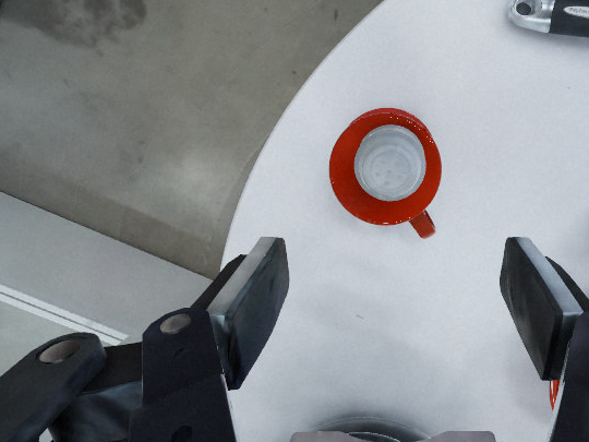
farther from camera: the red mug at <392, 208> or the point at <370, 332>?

The point at <370, 332>.

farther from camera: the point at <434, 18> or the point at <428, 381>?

The point at <428, 381>.

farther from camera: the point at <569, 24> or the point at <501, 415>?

The point at <501, 415>.

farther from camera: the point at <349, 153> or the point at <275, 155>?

The point at <275, 155>.

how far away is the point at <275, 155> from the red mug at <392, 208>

~13.8 cm.

